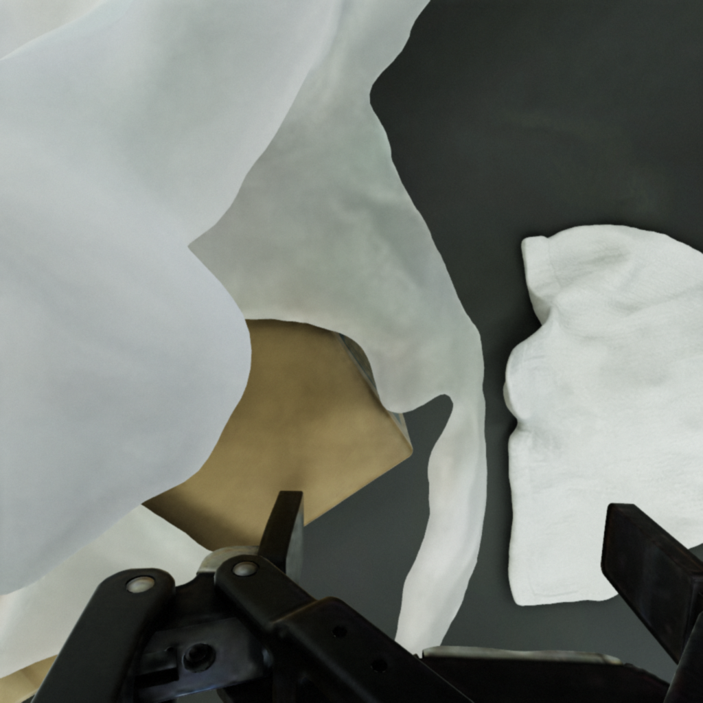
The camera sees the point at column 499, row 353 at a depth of 43 cm.
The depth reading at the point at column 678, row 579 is 12 cm.
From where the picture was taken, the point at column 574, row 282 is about 41 cm away.
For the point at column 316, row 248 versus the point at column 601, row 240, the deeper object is the point at column 601, row 240.
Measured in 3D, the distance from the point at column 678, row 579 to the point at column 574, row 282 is 32 cm.
